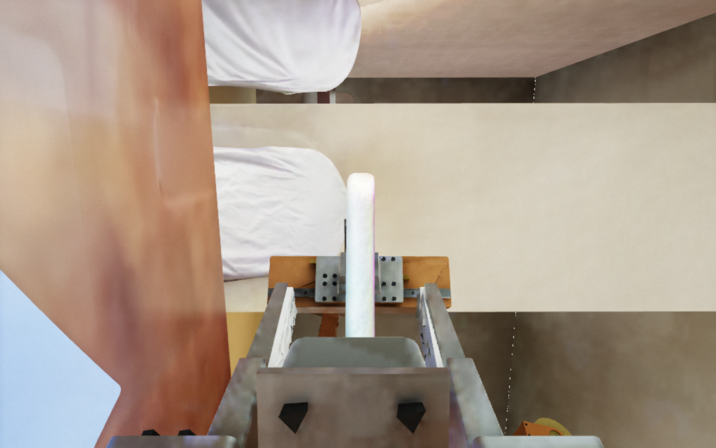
Measured from the camera, the closer of the spot at 33,156 and the smartphone @ 366,215 is the smartphone @ 366,215.
Measured from the camera, the closer of the spot at 315,173 and the spot at 201,342 is the spot at 201,342.
Measured from the camera, the closer of the spot at 189,199 and the spot at 154,382 is the spot at 154,382.
Measured from the camera, the closer of the spot at 186,202 and the spot at 110,250 is the spot at 110,250.
